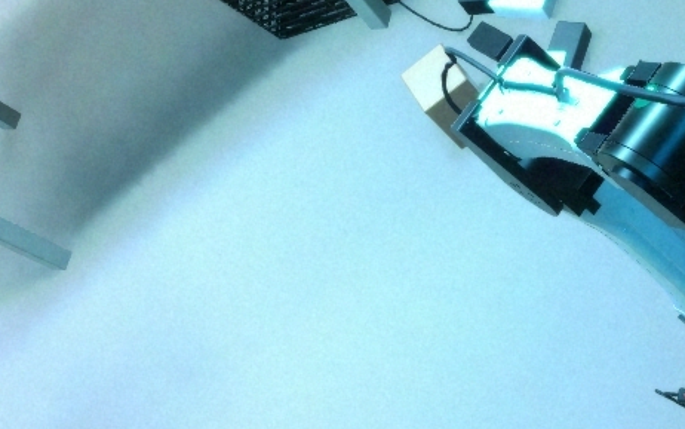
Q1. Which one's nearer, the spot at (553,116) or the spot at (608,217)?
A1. The spot at (553,116).

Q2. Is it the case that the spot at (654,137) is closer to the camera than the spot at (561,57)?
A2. Yes.

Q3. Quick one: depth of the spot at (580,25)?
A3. 220.9 centimeters.

